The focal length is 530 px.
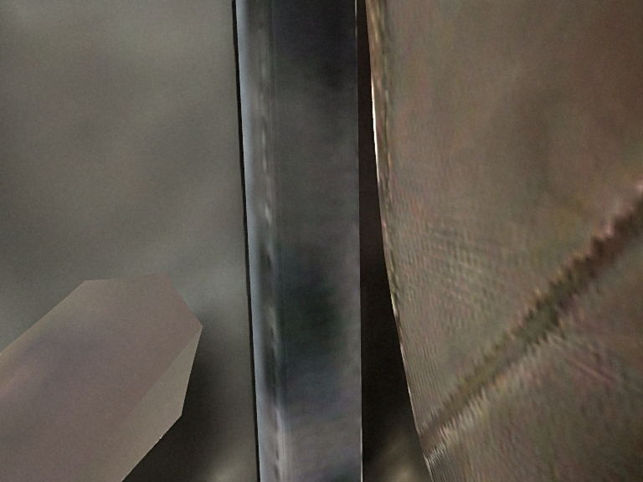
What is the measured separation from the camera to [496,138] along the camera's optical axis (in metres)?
0.09

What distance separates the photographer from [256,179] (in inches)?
4.74

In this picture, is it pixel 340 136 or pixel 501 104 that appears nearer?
pixel 501 104

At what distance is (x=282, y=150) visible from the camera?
0.364ft

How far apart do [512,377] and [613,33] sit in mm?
64

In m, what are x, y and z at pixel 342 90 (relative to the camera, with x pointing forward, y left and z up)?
(0.115, -0.004, 0.033)

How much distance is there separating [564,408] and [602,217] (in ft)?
0.12

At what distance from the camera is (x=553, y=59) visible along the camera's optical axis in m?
0.08

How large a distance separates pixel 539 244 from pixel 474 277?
0.02 metres

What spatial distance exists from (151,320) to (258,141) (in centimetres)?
10.2

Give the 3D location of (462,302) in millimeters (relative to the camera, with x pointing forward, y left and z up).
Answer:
(116, -31, -13)

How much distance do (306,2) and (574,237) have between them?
0.228ft

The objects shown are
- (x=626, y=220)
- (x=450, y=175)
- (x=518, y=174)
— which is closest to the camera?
(x=626, y=220)

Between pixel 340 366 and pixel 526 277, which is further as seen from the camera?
pixel 340 366

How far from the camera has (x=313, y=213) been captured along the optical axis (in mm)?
116

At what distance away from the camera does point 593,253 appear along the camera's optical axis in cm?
7.5

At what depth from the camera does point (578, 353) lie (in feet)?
0.27

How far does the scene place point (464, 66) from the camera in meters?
0.10

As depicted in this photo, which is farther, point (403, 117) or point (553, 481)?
point (403, 117)

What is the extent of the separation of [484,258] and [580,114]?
37mm

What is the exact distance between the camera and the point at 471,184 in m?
0.10

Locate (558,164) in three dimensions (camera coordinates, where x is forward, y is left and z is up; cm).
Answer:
(8.0, -3.6, 1.2)

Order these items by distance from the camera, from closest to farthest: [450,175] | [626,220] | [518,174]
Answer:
1. [626,220]
2. [518,174]
3. [450,175]
